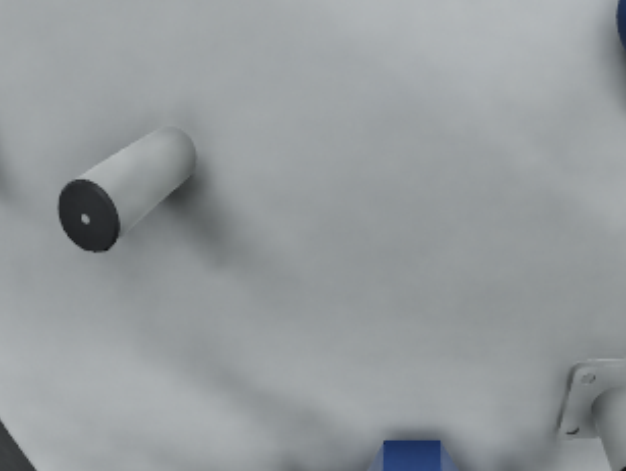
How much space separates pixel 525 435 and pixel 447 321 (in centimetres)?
2.9

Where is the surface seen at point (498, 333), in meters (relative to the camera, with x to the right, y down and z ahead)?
(0.026, 0.014, 0.063)

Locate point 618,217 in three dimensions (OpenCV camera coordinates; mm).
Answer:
(38, -3, 52)

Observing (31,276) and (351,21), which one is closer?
(351,21)

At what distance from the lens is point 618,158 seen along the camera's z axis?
0.160 feet

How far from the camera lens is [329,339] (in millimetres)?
69

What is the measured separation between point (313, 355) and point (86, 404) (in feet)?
0.18

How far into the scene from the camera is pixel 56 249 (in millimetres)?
73

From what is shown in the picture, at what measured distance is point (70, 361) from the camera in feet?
0.28

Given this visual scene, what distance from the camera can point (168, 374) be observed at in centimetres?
8.0

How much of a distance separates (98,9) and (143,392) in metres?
0.06

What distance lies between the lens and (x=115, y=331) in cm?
7.8

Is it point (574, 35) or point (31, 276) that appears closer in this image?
point (574, 35)

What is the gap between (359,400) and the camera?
0.243ft

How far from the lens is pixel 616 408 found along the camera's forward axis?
0.06 m

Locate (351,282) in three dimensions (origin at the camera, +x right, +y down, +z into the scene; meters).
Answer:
(0.005, 0.006, 0.064)

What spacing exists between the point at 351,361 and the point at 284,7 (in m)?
0.05

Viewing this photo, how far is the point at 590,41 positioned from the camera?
4.4cm

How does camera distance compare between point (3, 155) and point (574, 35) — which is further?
point (3, 155)
